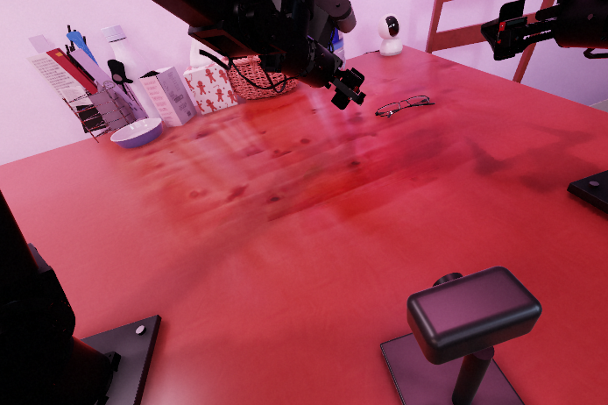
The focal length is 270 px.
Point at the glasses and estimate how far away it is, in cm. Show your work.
Position in the image: (392, 108)
Edges: (374, 114), (429, 98)
Apparent size = √((429 - 374)² + (114 - 98)²) = 57 px
Physical size ≈ 12.7 cm
Distance from the camera = focal length × physical size / apparent size = 270 × 12.7 / 57 = 60.2 cm
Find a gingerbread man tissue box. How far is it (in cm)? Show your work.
Position in the image: (211, 86)
Edges: (192, 94), (228, 78)
Apparent size = √((228 - 192)² + (94 - 78)²) = 39 px
Physical size ≈ 11.6 cm
Distance from the camera = focal length × physical size / apparent size = 270 × 11.6 / 39 = 80.3 cm
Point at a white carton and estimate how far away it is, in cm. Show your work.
Position in the image: (176, 95)
Edges: (154, 105), (184, 87)
Apparent size = √((184 - 154)² + (105 - 87)²) = 35 px
Physical size ≈ 10.3 cm
Distance from the camera = focal length × physical size / apparent size = 270 × 10.3 / 35 = 79.5 cm
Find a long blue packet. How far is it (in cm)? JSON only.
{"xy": [71, 35], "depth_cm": 74.4}
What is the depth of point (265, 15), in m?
0.28
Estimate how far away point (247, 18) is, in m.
0.28
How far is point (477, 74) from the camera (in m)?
0.68
